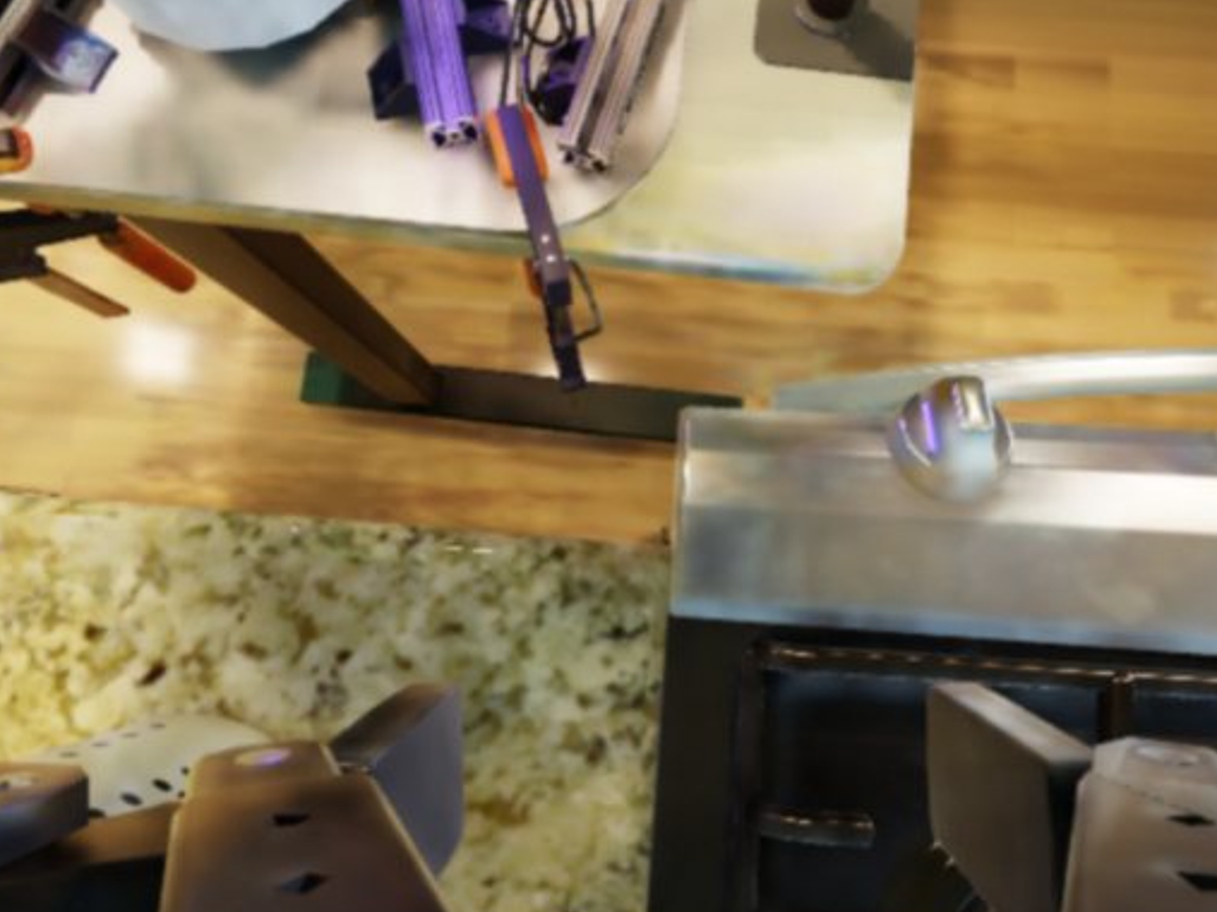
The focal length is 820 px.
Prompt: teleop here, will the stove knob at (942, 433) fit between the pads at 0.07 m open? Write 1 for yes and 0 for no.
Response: 1

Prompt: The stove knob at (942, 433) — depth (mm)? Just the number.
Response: 317

